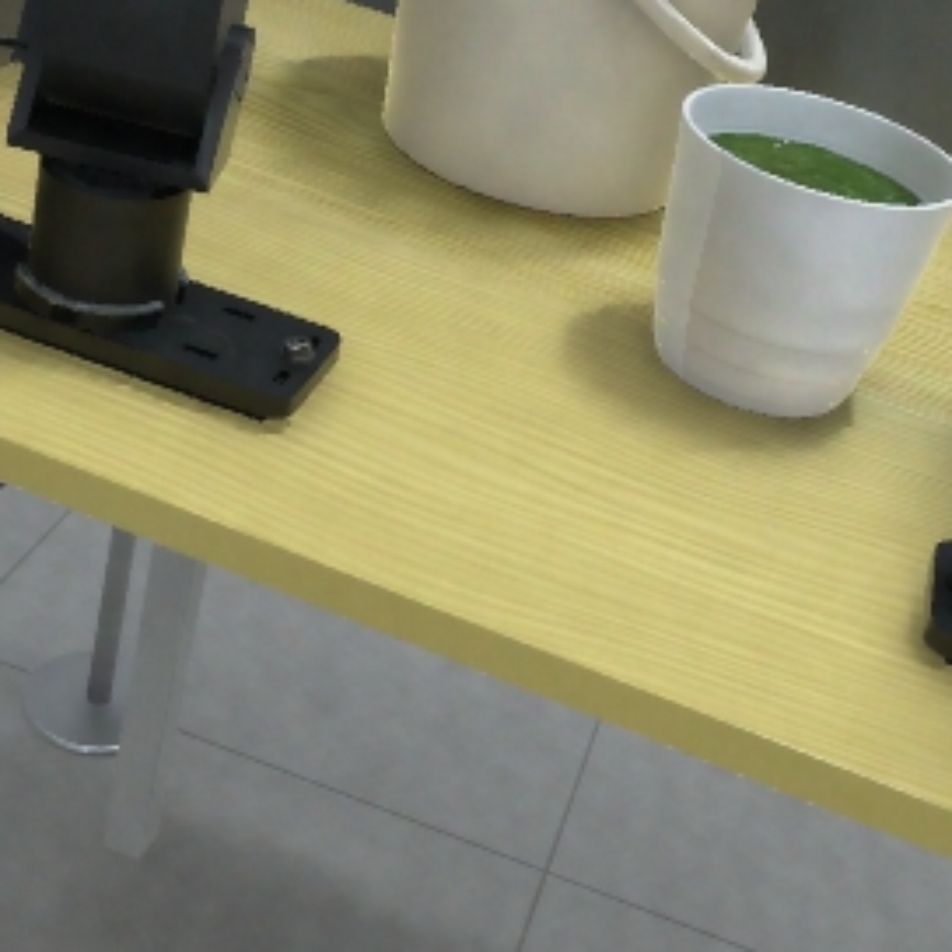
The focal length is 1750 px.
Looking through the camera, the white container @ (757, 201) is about 74.3 cm away.
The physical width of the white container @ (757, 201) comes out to 11.6 cm.
